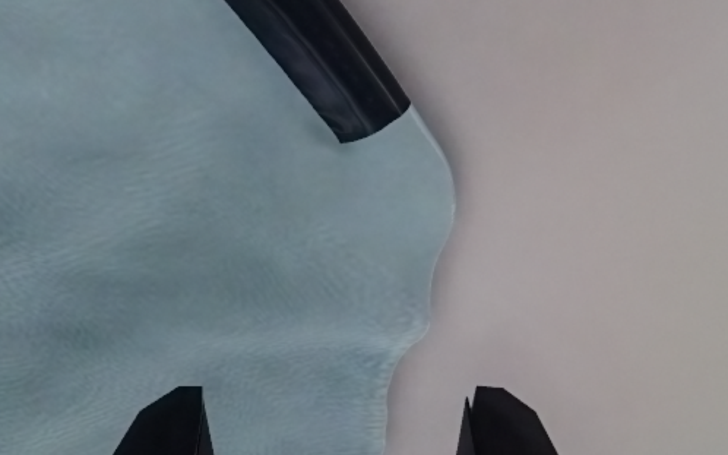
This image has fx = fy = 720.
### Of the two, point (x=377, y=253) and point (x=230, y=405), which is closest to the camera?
Point (x=377, y=253)

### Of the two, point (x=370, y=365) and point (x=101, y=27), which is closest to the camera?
Point (x=101, y=27)

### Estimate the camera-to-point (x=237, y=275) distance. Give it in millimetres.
~157 millimetres

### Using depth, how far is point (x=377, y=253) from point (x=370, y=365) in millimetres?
~35 millimetres

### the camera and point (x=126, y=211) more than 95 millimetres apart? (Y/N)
Y

